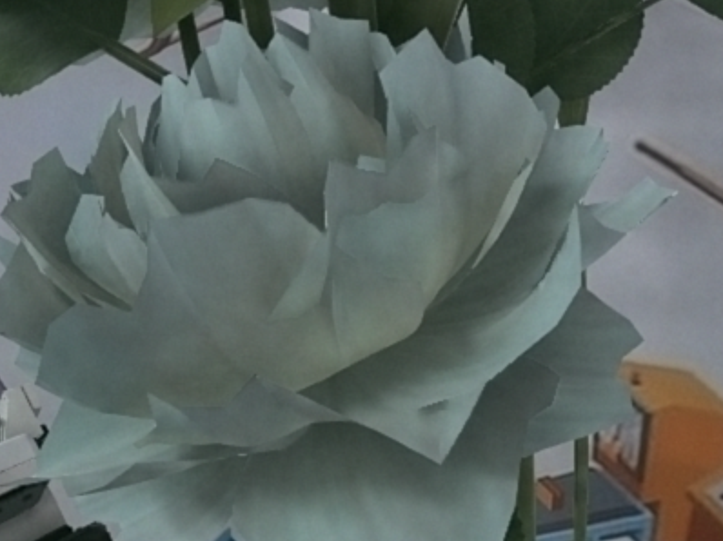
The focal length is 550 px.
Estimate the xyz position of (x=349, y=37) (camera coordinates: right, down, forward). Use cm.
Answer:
(-0.1, -1.8, 4.0)

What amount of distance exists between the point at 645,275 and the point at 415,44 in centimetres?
28.6

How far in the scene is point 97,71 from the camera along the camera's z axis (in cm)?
49.7

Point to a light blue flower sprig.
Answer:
(376,224)

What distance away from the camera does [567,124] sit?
159 millimetres

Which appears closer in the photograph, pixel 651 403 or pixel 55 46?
pixel 55 46

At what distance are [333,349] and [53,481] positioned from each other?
57.7 centimetres

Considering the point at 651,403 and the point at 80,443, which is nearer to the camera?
the point at 80,443

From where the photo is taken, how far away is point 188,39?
3.61 inches

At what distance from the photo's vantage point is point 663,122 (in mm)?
261

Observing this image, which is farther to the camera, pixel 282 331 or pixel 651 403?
pixel 651 403

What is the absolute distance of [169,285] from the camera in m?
0.027

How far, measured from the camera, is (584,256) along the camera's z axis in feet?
0.110

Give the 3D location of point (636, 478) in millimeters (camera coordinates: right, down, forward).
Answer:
(161, 121, 277)

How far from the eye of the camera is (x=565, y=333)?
2.12 inches

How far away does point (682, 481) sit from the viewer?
25.4 cm

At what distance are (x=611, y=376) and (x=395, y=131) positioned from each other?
34mm
